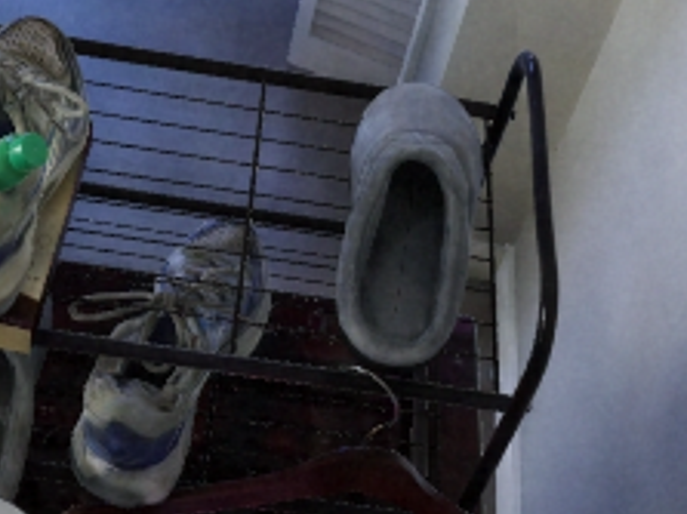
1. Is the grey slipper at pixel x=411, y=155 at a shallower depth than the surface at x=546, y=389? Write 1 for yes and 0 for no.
1
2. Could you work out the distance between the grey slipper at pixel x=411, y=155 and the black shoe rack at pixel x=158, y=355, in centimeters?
About 23 cm.
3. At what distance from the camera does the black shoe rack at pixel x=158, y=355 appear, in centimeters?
About 99 cm.
